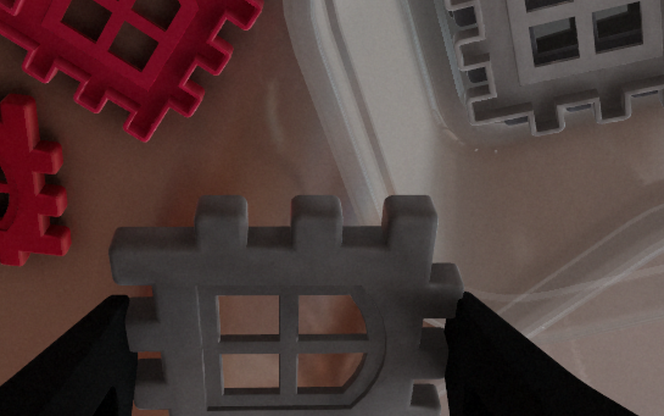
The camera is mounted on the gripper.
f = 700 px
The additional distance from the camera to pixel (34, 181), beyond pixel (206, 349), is 75 millimeters.
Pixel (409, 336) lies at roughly 114 millimeters from the camera.
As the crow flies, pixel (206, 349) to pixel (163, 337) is 8 millimeters.
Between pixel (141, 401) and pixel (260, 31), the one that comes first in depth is pixel (141, 401).
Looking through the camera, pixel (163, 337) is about 111 millimeters away.
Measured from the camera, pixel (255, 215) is 201 millimeters away.
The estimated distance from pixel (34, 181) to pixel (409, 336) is 123 millimeters.
